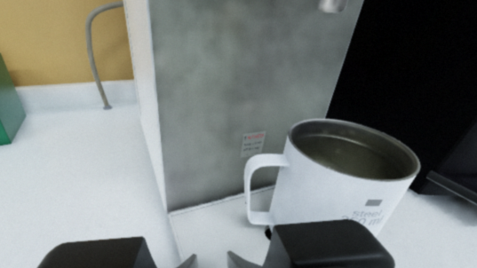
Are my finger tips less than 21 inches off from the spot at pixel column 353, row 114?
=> yep
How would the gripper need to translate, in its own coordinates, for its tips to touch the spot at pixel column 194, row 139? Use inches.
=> 0.4 to the left, then 2.0 up, then 3.1 forward
